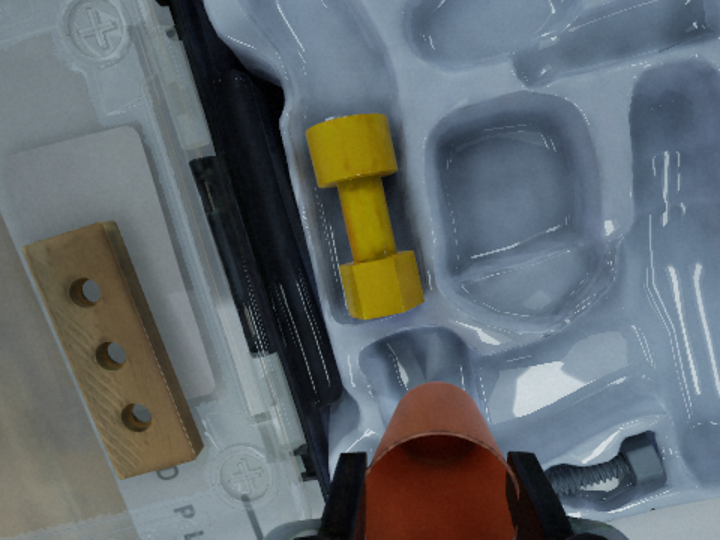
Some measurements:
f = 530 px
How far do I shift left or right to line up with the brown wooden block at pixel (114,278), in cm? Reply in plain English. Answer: The lateral move that lines the hand up with the brown wooden block at pixel (114,278) is 13.2 centimeters to the left.
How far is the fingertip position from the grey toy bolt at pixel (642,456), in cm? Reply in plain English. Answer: From the fingertips, the distance to the grey toy bolt at pixel (642,456) comes to 9.7 centimeters.
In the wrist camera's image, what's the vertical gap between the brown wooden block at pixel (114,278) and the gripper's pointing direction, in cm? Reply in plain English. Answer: In the end effector frame, the vertical misalignment between the approach axis and the brown wooden block at pixel (114,278) is 4.2 centimeters up.
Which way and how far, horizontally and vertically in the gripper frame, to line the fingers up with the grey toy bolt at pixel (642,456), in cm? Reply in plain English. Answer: The alignment correction needed for the grey toy bolt at pixel (642,456) in the gripper's own frame is 8.1 centimeters to the right and 1.9 centimeters down.
